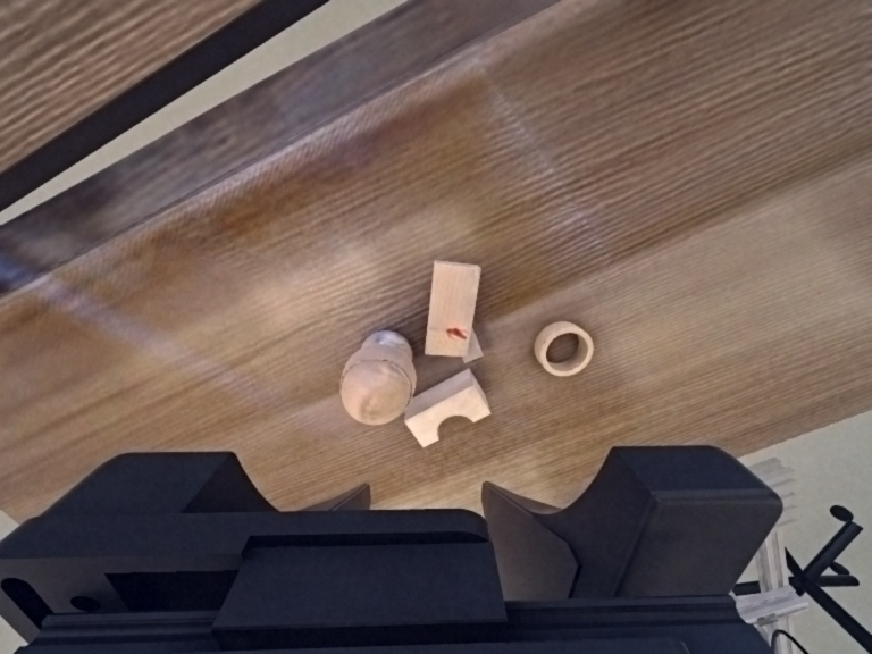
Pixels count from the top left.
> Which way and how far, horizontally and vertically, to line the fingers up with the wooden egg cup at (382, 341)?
3.4 centimetres left / 2.7 centimetres up.
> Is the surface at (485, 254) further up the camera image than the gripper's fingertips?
Yes.
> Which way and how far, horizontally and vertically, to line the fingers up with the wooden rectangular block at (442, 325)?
1.1 centimetres right / 5.3 centimetres up.
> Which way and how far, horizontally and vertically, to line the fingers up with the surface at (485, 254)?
4.5 centimetres right / 8.9 centimetres up.
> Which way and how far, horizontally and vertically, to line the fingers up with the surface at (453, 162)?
2.0 centimetres right / 15.0 centimetres up.
